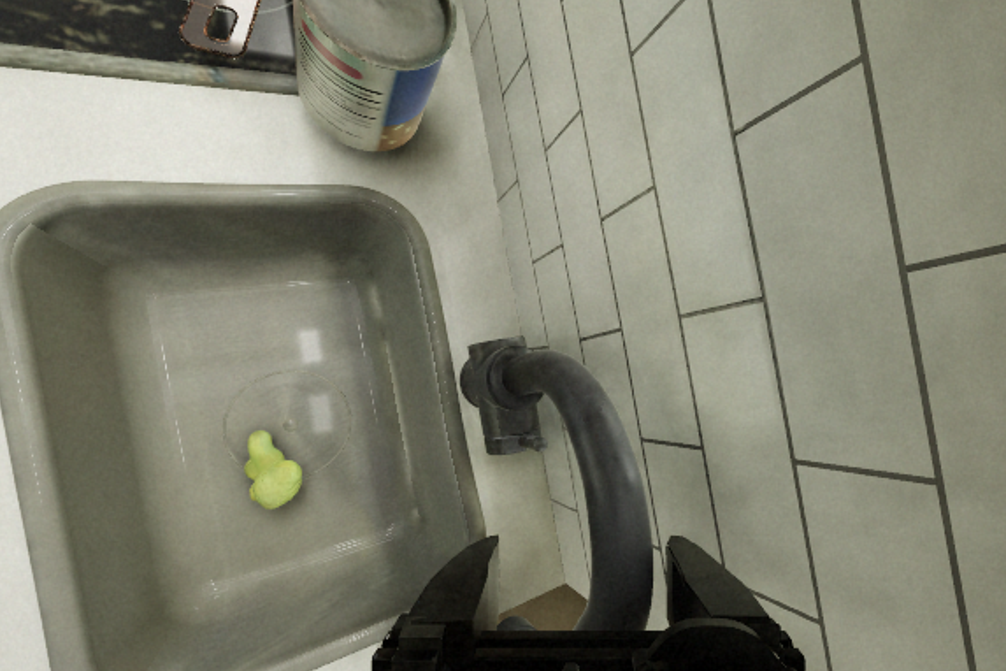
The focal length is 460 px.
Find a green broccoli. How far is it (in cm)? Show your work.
Position in the image: (274, 492)
Opposite edges: (249, 455), (291, 499)
Apparent span = sqrt((291 - 249)^2 + (499 - 455)^2) = 61 px
True span: about 3.5 cm
Depth = focal length * true span / apparent span = 460 * 3.5 / 61 = 26.4 cm
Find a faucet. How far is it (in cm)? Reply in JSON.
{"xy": [620, 471], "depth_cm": 14.4}
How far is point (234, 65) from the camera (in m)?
0.230
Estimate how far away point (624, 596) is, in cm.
13.6
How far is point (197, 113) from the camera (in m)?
0.224
